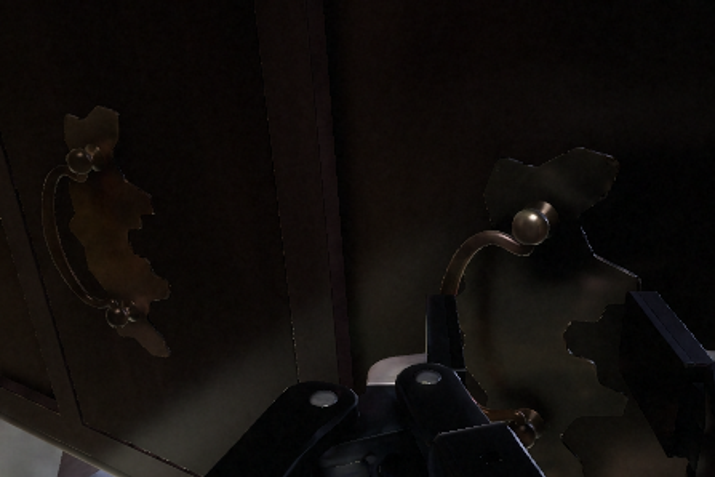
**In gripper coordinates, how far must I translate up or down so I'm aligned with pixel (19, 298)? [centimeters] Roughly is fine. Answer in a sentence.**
The up/down offset of pixel (19, 298) from the tool axis, in the gripper frame, is 6 cm down.

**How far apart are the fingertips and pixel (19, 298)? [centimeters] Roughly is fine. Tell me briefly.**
Straight-line range from the fingertips to pixel (19, 298): 28 cm.

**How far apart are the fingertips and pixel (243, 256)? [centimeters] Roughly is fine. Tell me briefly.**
Straight-line range from the fingertips to pixel (243, 256): 11 cm.

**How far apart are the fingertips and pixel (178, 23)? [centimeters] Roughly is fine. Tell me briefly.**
Straight-line range from the fingertips to pixel (178, 23): 14 cm.

